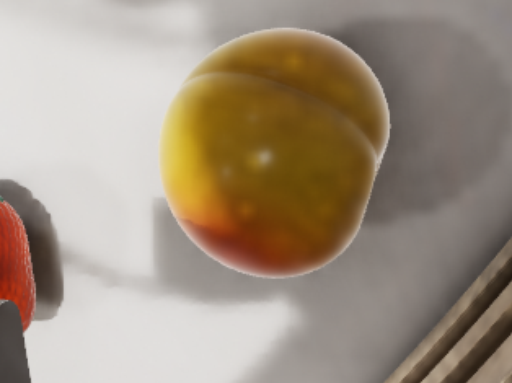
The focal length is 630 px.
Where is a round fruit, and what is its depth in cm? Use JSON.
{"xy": [279, 136], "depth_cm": 12.7}
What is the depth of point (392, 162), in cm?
18.9
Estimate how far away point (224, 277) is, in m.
0.196
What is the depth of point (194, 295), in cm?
19.7
